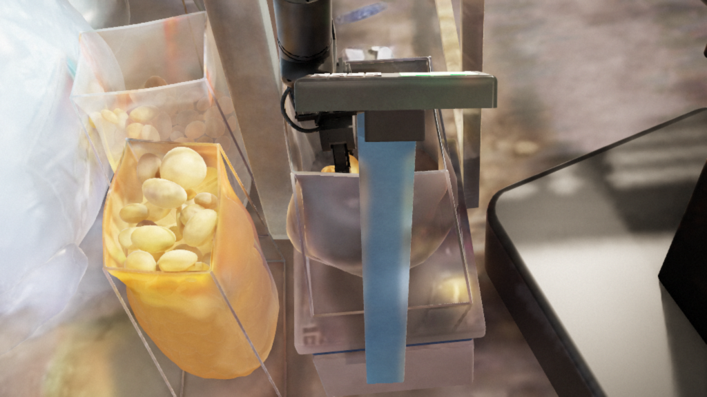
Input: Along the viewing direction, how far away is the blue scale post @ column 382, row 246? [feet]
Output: 3.7ft
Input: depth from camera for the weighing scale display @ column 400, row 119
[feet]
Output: 3.0ft
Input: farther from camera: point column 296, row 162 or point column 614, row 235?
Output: Point column 614, row 235
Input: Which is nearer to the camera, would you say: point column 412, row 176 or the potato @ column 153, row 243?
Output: Point column 412, row 176
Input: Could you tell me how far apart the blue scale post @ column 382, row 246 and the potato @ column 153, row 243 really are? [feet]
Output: 1.5ft
